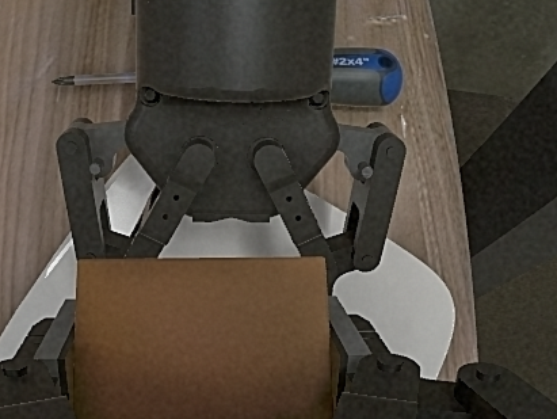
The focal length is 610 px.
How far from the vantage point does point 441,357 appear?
31.2cm

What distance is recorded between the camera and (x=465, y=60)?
4.401 ft

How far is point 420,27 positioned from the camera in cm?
42.0

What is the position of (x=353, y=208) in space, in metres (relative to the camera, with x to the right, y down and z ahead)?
(0.033, -0.001, 0.268)

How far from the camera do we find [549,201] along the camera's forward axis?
65.7 cm

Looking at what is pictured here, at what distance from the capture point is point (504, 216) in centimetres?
76.5

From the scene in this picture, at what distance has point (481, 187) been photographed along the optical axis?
835 mm

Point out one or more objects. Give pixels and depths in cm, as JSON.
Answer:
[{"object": "orange brown block", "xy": [274, 369], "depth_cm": 12.3}]

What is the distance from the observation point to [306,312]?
0.420 feet

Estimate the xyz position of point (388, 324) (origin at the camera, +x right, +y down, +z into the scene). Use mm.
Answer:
(60, 61, 323)

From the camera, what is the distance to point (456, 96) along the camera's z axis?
4.896ft

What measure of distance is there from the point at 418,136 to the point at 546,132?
0.36 meters
